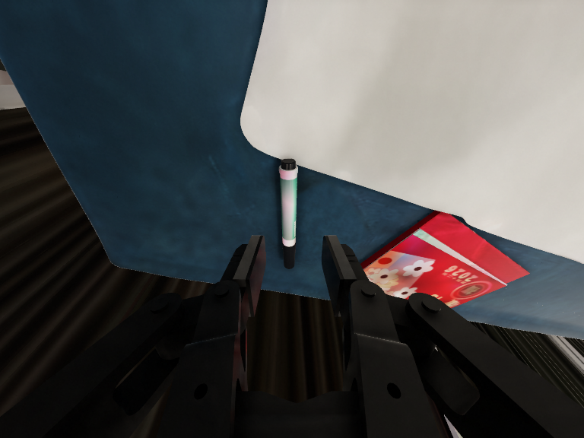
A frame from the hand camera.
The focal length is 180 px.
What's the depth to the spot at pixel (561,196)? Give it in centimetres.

17.0 centimetres.

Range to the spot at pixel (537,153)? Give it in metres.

0.143 metres.

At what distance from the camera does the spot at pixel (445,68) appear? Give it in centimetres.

11.0 centimetres.

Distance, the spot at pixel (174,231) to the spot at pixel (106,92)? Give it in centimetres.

13.2 centimetres.

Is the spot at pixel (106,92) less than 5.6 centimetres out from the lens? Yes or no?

No.

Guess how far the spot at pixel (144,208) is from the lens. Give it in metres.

0.188 metres.

